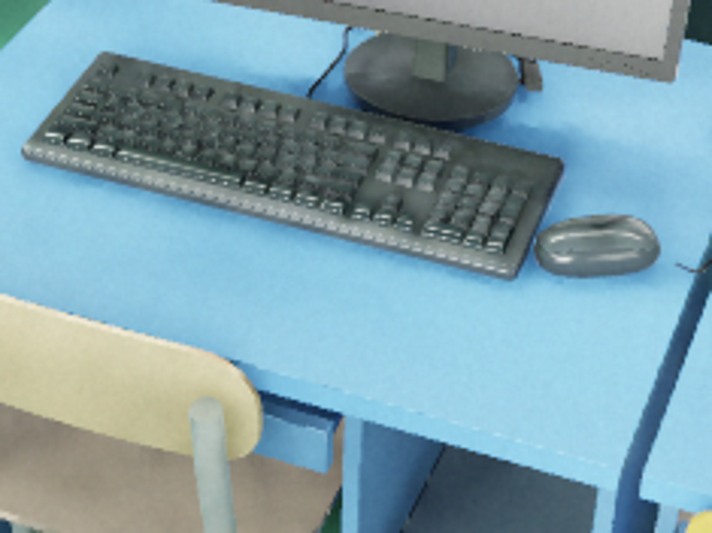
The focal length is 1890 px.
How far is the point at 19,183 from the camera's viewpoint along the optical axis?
65.90 inches

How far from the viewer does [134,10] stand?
189.1 centimetres

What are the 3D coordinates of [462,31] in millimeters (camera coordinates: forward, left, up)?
(1715, -96, 214)

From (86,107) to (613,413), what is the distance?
571 millimetres

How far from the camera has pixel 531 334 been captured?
153.6cm

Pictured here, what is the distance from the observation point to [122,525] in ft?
5.814

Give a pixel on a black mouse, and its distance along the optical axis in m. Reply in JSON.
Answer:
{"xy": [558, 246], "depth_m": 1.580}

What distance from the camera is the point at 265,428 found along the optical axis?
1593mm

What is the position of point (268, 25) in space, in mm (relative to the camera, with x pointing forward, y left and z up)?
(1877, 87, 239)

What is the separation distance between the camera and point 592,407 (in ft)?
4.833

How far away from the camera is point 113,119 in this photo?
1.709 metres

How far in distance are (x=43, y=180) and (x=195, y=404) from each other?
29.1 cm

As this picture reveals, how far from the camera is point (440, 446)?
75.33 inches

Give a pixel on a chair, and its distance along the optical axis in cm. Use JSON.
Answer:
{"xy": [116, 419], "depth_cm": 157.6}
